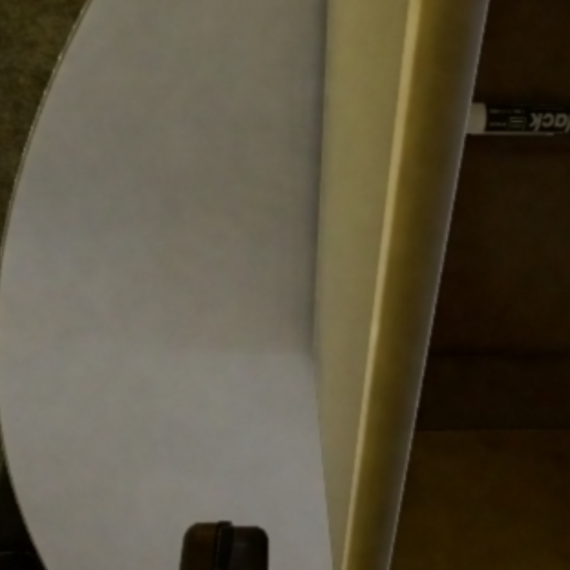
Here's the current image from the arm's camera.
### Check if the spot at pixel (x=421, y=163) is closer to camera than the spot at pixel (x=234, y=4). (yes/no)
Yes

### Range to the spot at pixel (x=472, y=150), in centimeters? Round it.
50 cm

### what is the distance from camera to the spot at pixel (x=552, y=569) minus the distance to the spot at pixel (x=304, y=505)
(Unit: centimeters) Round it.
-25 cm

